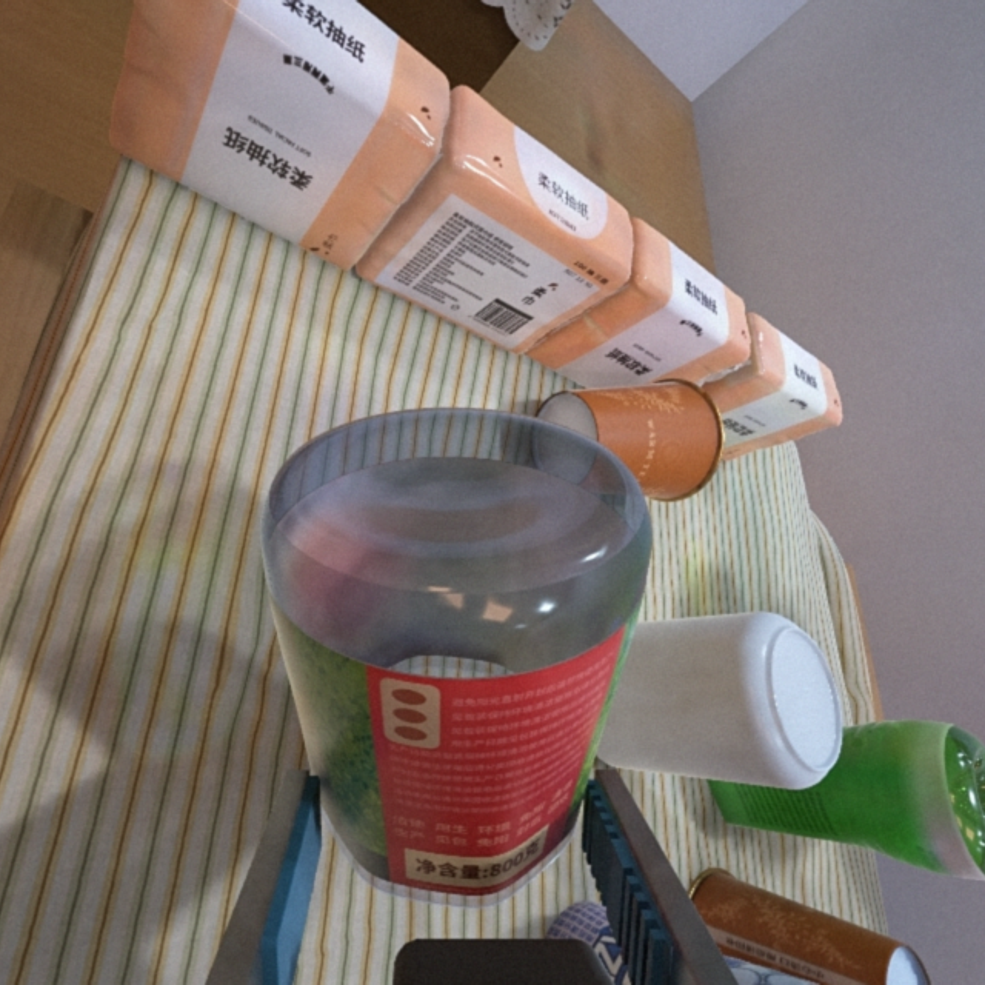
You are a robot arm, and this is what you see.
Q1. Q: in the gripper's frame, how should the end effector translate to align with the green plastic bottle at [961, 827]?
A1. Right 9.0in and down 3.1in.

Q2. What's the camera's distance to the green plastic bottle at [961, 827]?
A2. 9.8in.

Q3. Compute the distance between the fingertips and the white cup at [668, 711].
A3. 5.7in.

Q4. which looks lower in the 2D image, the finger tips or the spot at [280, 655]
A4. The finger tips.

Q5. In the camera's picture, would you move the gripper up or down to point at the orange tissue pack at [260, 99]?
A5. Up.

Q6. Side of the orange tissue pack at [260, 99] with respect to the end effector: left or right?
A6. Left.

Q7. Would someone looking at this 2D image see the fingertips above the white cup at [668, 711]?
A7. No.

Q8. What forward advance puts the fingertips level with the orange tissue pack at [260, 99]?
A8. 3.8in.

